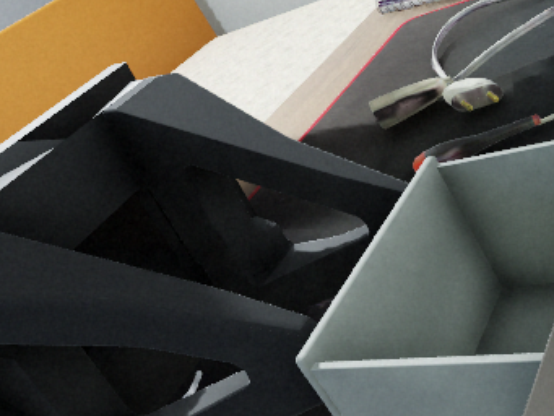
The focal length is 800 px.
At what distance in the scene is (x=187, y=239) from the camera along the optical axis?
0.672 ft

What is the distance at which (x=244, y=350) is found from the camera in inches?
5.26

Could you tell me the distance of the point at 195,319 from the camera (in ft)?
0.44

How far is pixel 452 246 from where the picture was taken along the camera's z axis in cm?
15.2

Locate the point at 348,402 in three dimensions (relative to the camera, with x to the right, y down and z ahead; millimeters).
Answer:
(11, 28, 122)

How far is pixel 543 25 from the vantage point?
592 millimetres

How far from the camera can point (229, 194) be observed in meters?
0.20

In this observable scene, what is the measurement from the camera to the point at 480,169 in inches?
5.78

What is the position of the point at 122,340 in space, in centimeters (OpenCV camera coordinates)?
(-2.4, 2.1, 14.3)

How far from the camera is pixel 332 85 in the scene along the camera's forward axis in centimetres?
76.1

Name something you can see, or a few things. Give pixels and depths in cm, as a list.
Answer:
- white extension cord (457, 91): 52.3 cm
